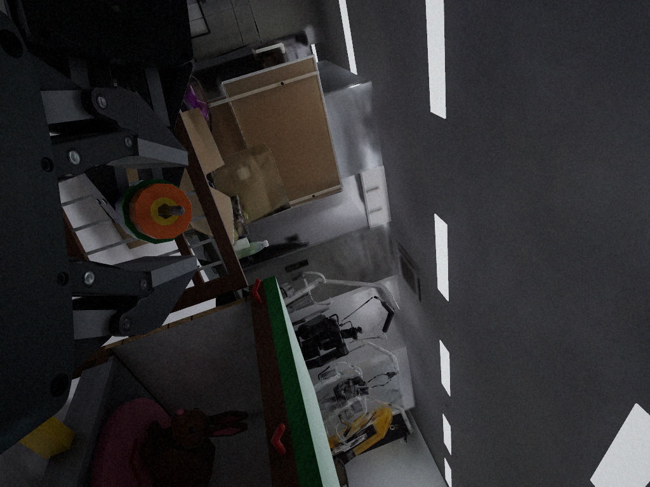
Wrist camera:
What's the 3D distance pixel <6, 129> to the orange disc near <153, 194> in inches? Format: JSON
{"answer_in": 5.0}
Need depth of pixel <101, 135> from the camera. Report lengths in inches. Format: JSON
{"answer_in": 4.3}
closer to camera: the rabbit near <173, 457> or the orange disc near <153, 194>? Format: JSON
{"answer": "orange disc"}
Distance from pixel <165, 328> to pixel <101, 135> in inches? Format: JSON
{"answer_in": 9.9}
Is the distance from the camera to pixel <6, 129> smaller than the distance from the camera to pixel <218, 364>? Format: JSON
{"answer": true}
